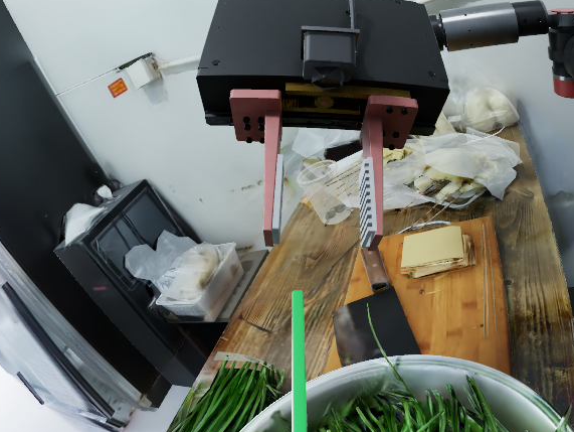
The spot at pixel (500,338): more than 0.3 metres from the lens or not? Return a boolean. True
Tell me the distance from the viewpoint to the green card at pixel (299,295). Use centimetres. Approximately 15 centimetres
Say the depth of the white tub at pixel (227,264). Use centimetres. Approximately 143 centimetres
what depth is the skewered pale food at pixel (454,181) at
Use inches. Approximately 30 inches
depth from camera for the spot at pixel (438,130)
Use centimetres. Approximately 94 centimetres
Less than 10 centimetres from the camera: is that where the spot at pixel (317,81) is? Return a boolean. False
